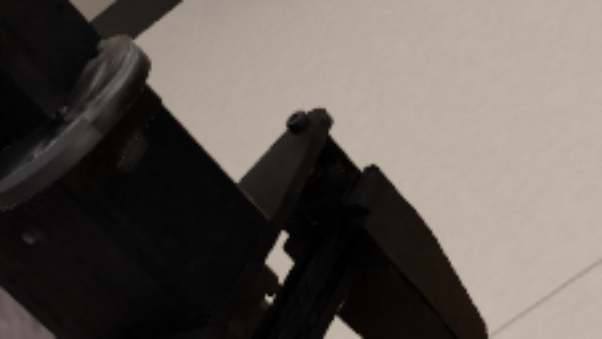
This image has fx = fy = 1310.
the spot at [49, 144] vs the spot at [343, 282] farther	the spot at [343, 282]
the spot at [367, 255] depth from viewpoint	28.1 cm
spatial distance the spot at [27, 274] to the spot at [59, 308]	1.0 cm
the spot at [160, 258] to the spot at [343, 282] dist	5.2 cm
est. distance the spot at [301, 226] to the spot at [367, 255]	1.8 cm
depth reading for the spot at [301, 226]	29.1 cm
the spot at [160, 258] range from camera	24.0 cm
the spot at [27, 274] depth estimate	25.9 cm
